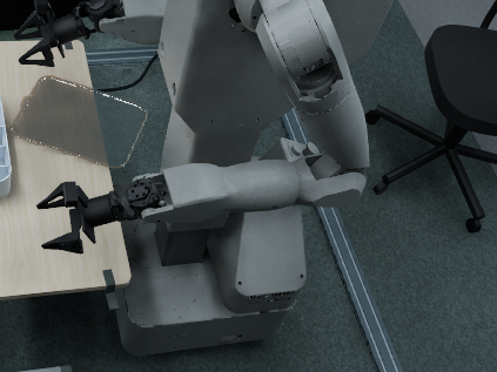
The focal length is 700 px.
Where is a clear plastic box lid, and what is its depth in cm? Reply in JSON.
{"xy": [60, 117], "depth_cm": 180.5}
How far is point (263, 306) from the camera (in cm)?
198.0
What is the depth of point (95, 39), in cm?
287.3
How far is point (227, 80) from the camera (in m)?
1.398
